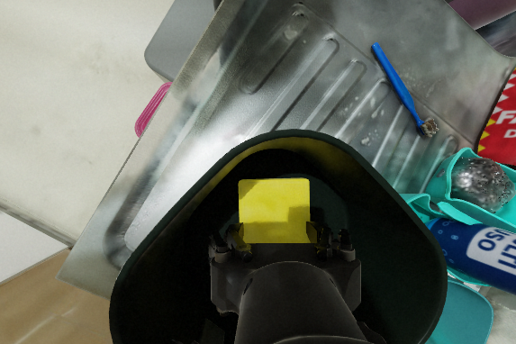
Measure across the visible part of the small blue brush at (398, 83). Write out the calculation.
Real size ≈ 15.1 cm
Edges: (372, 44), (432, 134)
Size in the image = sqrt((432 - 372)^2 + (134 - 44)^2) = 108 px
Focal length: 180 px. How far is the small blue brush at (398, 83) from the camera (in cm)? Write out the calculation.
Distance from the camera = focal length * real size / size in the image = 180 * 15.1 / 108 = 25.2 cm
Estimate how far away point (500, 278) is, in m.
0.19
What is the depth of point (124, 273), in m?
0.11
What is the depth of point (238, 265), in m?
0.10
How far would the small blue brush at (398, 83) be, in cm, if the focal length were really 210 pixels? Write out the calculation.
Distance from the camera = focal length * real size / size in the image = 210 * 15.1 / 108 = 29.4 cm
